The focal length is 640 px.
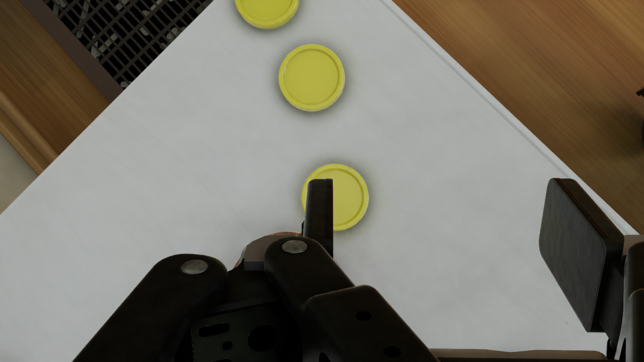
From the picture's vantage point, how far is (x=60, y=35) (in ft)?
3.313

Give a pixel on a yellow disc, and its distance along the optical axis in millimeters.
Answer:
(322, 77), 311 millimeters

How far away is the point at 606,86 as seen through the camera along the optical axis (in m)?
0.925

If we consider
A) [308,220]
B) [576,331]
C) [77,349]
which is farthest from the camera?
[77,349]

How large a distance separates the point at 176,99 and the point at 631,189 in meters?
0.782

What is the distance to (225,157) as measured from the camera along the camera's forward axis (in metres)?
0.320

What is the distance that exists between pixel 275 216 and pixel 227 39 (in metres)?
0.092

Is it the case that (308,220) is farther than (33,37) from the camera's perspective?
No

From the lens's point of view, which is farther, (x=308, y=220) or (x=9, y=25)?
(x=9, y=25)

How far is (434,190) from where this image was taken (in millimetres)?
308

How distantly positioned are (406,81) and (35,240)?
203mm

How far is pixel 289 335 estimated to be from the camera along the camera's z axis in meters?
0.122

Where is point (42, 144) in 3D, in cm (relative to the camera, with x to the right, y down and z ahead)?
(-42.9, -5.7, 98.9)

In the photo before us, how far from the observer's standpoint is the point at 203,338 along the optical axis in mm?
116

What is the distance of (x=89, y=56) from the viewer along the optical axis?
100.3cm

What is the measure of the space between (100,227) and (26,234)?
0.039m

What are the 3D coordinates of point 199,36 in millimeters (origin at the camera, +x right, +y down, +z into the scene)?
(-62, -73, 325)

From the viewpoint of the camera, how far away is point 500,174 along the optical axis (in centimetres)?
30.5
